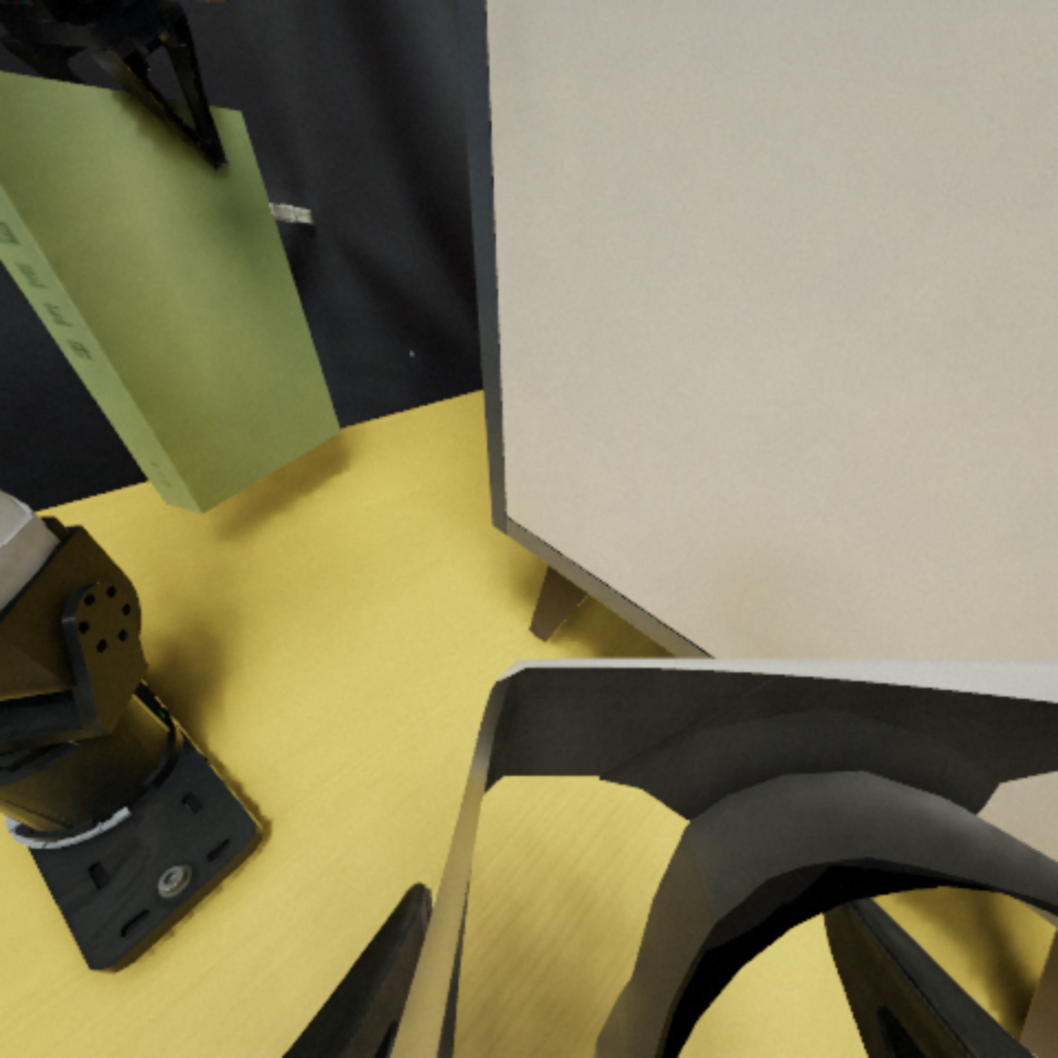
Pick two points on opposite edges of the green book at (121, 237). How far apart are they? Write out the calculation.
Actual size ≈ 19.1 cm
Opposite edges: (29, 300), (253, 149)
Size in pixels = √((253 − 29)² + (300 − 149)²) = 270 px
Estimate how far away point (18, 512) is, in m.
0.188
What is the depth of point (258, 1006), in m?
0.202
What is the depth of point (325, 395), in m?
0.472
